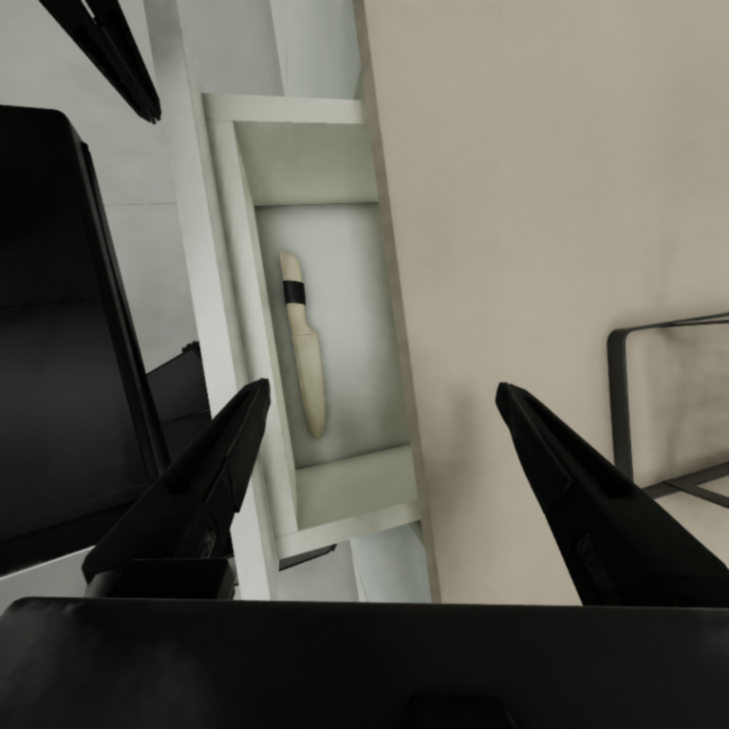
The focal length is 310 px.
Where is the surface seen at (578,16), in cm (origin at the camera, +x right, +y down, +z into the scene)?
(13.5, -22.0, 19.6)

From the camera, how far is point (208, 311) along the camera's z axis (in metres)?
0.18

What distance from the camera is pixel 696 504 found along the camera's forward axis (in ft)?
0.77

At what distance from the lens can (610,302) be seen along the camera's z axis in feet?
0.69

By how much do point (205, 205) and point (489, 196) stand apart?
16.5 centimetres

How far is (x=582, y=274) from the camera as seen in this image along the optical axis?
0.20 meters

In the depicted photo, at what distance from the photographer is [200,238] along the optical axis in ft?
0.57

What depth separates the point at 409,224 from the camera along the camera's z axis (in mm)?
174

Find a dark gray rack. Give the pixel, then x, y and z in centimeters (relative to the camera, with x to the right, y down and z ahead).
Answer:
[618,339], at (16.5, -1.6, 20.2)

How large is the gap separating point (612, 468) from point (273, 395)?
19.1 cm

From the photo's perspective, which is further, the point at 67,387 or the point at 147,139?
the point at 147,139

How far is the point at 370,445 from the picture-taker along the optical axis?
0.37 metres

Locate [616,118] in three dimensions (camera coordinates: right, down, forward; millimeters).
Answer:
(167, -163, 206)

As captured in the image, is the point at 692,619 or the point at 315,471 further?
the point at 315,471

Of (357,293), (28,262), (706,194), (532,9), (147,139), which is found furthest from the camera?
(147,139)

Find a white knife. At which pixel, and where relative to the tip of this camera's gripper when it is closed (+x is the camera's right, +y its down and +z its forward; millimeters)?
(302, 342), offset (-76, -36, 218)

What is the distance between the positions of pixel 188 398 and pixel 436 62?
0.64m

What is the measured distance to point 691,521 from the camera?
234mm

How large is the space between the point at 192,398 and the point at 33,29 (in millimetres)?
1027
